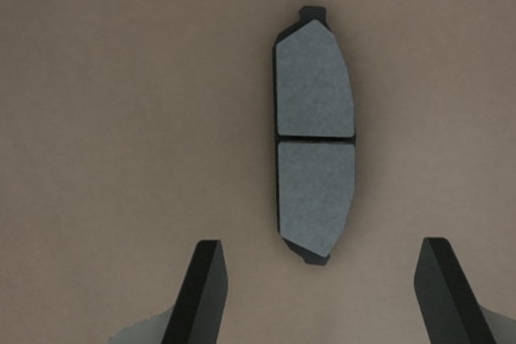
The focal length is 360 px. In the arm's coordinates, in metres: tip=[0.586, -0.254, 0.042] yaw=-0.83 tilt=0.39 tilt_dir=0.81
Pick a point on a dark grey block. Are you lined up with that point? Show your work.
Dark grey block: pixel (311, 157)
Going straight down, the gripper lands at: (319, 210)
Offset right in the image ≈ -0.004 m
Offset up in the image ≈ 0.024 m
Image right, in the arm's axes = (cos(yaw), sin(yaw)) = (cos(-0.83), sin(-0.83)) = (0.675, -0.738)
Image up, in the arm's axes = (-sin(yaw), cos(yaw)) = (0.738, 0.675)
Move = offset right · image right + offset up · image up = -0.004 · (0.675, -0.738) + 0.024 · (0.738, 0.675) = (0.015, 0.019) m
Target = tip + move = (0.586, -0.254) + (0.015, 0.019) = (0.601, -0.235) m
Length of the move = √(0.015² + 0.019²) = 0.024 m
Lined up (within 0.02 m)? 0.024 ≥ 0.02, so no
